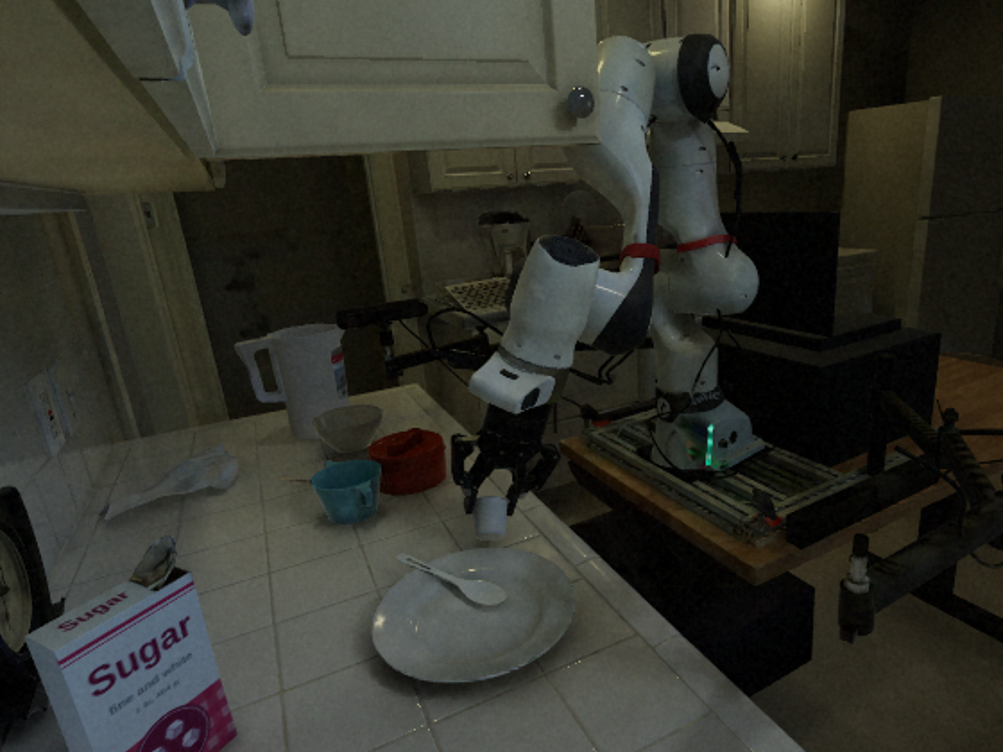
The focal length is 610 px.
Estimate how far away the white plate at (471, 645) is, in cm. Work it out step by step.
True size ~ 20.7 cm
Edges: (374, 615), (572, 615)
Size in the image = 572 - 374 = 198 px
Distance = focal length * true size / size in the image = 610 * 20.7 / 198 = 63.8 cm
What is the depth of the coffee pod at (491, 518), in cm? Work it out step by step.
True size ~ 5.6 cm
Edges: (491, 495), (491, 540)
Size in the image = 540 - 495 = 45 px
Distance = focal length * true size / size in the image = 610 * 5.6 / 45 = 75.9 cm
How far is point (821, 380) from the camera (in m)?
1.112
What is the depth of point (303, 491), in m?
0.982
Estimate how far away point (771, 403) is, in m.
1.227
